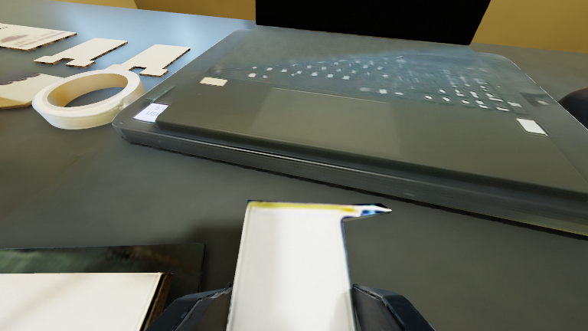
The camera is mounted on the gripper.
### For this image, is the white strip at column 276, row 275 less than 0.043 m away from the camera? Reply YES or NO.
NO.

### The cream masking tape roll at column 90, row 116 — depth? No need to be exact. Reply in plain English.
Maybe 0.21 m.

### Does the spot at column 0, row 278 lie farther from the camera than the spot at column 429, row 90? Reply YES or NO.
NO.

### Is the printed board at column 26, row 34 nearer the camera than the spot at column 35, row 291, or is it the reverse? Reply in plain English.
Closer: the spot at column 35, row 291

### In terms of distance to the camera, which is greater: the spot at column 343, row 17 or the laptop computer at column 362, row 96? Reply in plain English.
The spot at column 343, row 17, I'd say.

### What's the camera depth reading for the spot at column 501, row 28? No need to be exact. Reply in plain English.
0.82 m from the camera.

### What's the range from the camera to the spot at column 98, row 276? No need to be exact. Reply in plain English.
Looks like 0.11 m.

